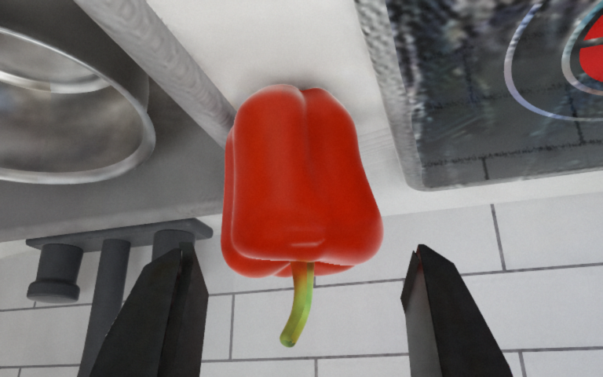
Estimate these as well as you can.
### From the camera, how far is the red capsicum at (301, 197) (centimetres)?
12 centimeters

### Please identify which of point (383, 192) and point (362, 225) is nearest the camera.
Point (362, 225)

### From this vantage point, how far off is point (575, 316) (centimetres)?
21 centimeters

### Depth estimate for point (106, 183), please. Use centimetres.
25 centimeters

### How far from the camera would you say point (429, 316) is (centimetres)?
10 centimeters

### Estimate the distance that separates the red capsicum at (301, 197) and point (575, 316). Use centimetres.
17 centimeters

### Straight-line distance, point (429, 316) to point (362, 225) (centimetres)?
3 centimeters

